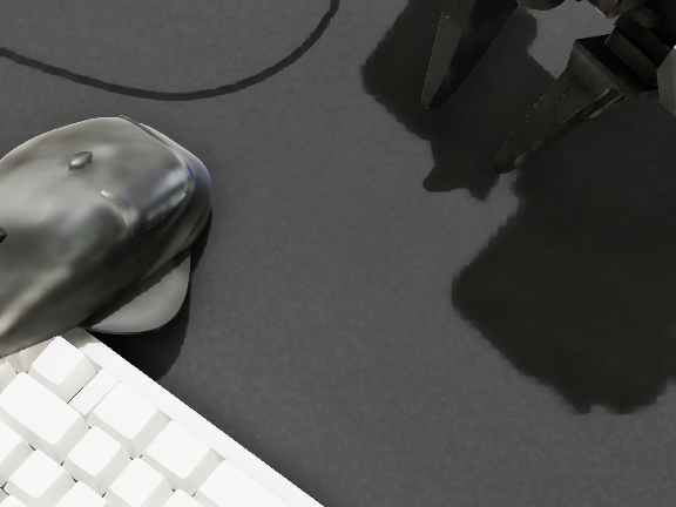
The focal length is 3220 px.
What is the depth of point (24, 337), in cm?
112.4
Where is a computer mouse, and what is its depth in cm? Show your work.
Location: (99, 224)
Edges: (105, 117), (105, 333)
Size in the image = 333 - 117 = 216 px
True size ~ 8.0 cm
Depth = focal length * true size / size in the image = 3220 * 8.0 / 216 = 119.3 cm
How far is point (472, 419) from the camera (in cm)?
115.4
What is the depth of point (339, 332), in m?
1.168
